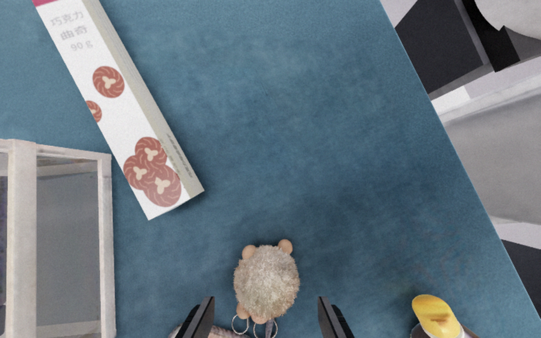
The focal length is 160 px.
A string stretched from the long white box at (103,64) to the plush keychain at (258,277) would measure 255 mm.
The camera sees the plush keychain at (258,277) at a depth of 144 mm.
Between the long white box at (103,64) and the spot at pixel (463,7), the one that comes first in depth is the long white box at (103,64).
